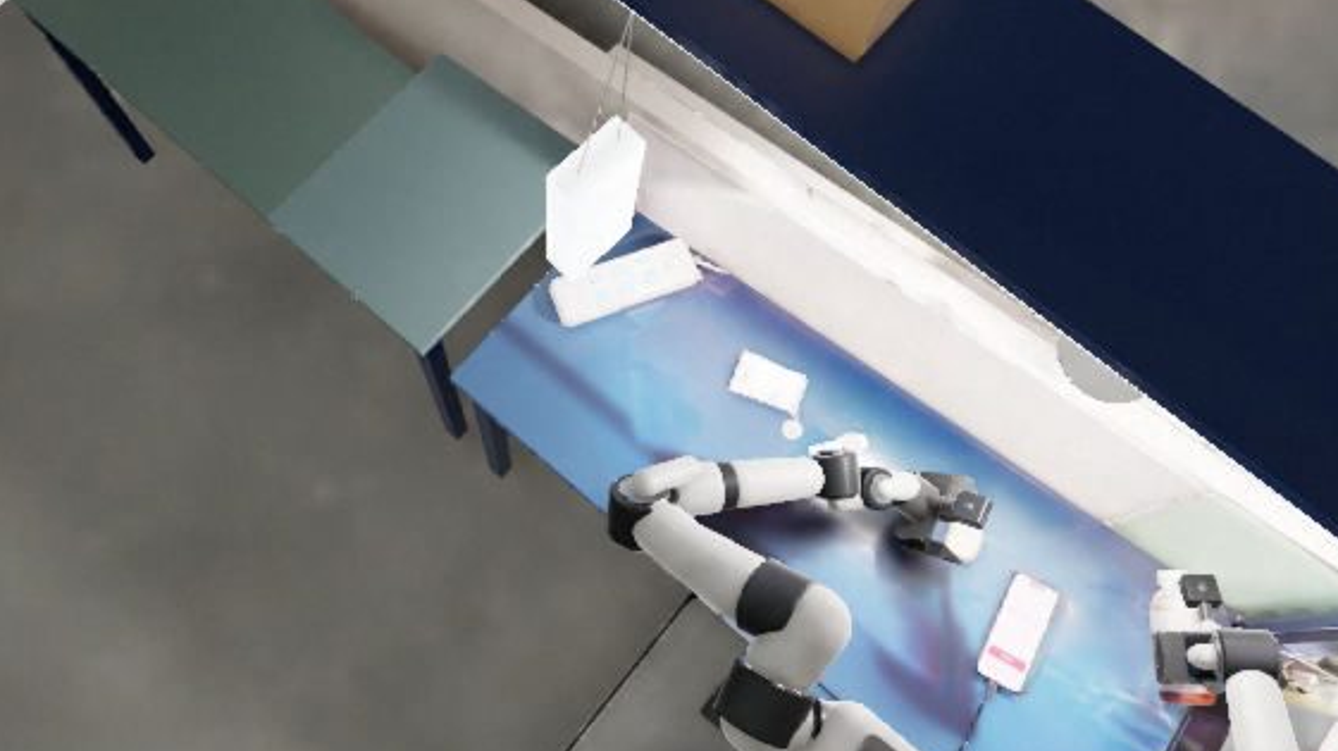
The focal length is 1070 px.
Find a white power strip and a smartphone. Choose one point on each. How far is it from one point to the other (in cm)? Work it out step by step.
White power strip: at (614, 275), depth: about 165.3 cm
Smartphone: at (1005, 666), depth: about 150.8 cm
Gap across the image: about 78.4 cm
Depth gap = 165.3 - 150.8 = 14.5 cm
Total distance = sqrt(gap across the image^2 + depth gap^2) = sqrt(78.4^2 + 14.5^2) = 79.7 cm
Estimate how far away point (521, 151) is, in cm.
175.0
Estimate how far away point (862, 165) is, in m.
1.037
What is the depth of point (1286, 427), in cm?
96.4
